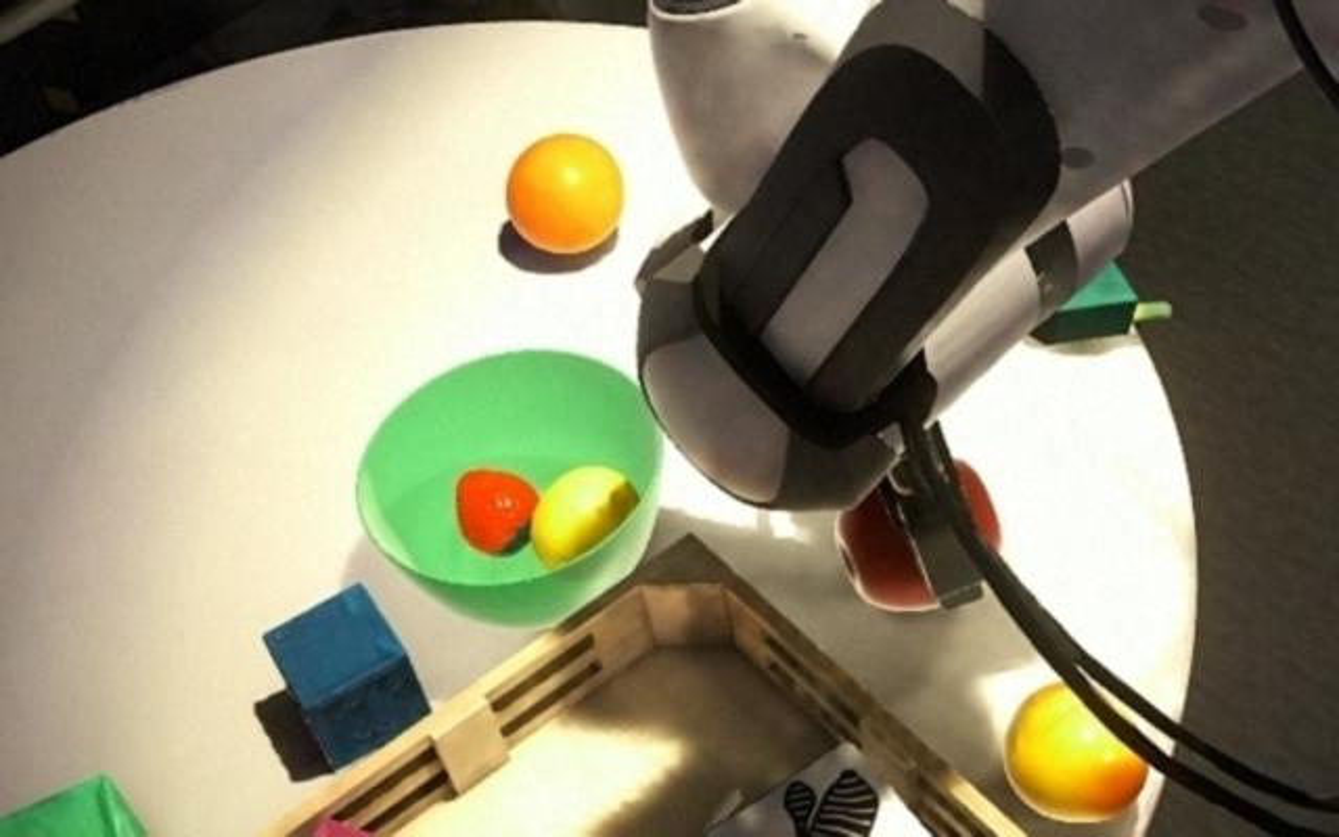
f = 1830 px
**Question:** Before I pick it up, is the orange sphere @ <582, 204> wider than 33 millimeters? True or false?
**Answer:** True

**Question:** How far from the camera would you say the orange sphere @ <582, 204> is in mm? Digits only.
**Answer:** 1062

